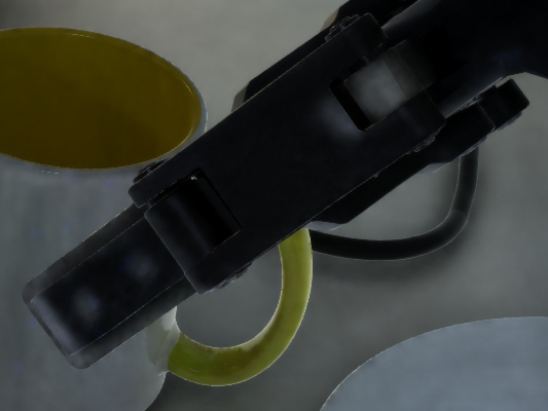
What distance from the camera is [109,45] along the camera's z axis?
2.528 feet

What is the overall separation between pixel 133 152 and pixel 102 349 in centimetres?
26.0

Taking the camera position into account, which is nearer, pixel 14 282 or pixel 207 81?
pixel 14 282

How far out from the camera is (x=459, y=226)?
877 mm

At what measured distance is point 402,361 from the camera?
2.583 feet

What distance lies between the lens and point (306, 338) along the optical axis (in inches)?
32.37

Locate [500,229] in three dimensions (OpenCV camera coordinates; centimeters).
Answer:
(7.9, 0.8, 89.4)

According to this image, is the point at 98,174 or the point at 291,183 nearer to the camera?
the point at 291,183

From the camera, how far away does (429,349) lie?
2.606 ft

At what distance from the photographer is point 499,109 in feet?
1.792

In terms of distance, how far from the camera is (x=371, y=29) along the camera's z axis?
1.560 feet

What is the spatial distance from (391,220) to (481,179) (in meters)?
0.049

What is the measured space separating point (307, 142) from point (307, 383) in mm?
330

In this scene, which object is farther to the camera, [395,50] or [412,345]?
[412,345]

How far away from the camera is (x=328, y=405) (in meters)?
0.761

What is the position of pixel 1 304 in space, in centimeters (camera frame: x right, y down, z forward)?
(-7.8, 2.8, 73.1)

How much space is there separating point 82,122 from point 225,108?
0.504 feet
